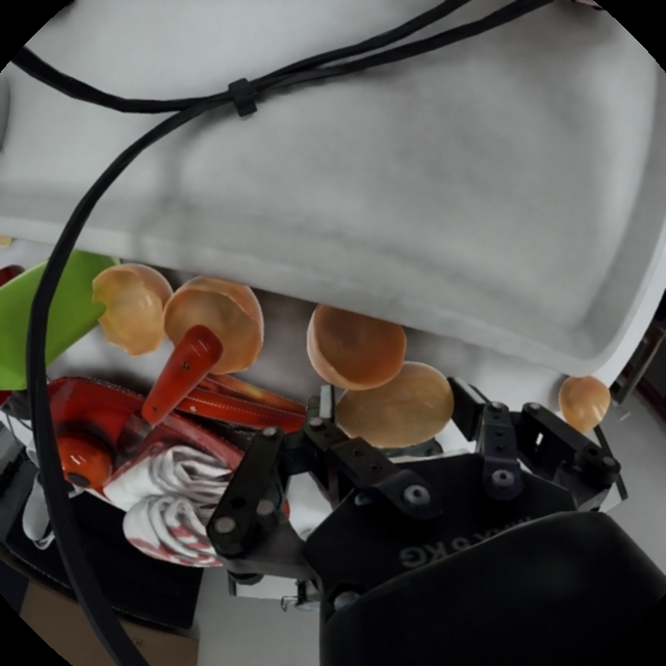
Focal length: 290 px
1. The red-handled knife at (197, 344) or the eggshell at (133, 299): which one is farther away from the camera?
the eggshell
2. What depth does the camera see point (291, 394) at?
17.4 cm
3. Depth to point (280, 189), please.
11.1 cm
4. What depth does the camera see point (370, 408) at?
13.3 cm
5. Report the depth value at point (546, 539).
2.7 cm
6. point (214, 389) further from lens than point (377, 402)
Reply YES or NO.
YES
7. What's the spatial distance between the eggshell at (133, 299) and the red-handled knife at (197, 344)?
7.1 cm
